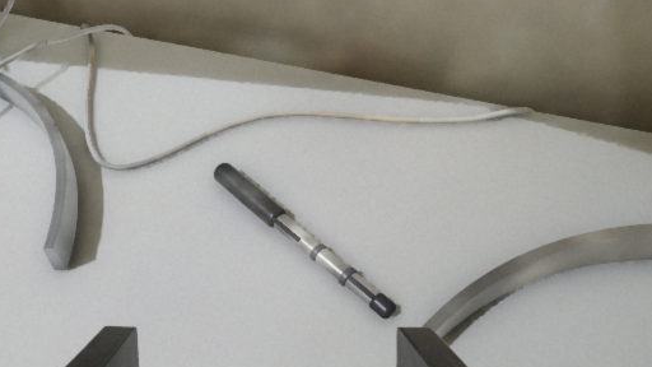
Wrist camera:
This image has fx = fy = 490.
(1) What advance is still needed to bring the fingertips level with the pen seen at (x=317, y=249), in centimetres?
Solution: About 14.8 centimetres
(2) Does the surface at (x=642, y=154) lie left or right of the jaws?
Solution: Right
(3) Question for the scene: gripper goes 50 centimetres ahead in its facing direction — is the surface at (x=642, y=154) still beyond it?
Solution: No
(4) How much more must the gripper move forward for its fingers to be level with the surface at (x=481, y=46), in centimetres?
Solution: About 25.9 centimetres
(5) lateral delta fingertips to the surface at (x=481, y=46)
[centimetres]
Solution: Right: 15.5 centimetres
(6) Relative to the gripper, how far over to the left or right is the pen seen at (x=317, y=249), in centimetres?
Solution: Right: 2.5 centimetres
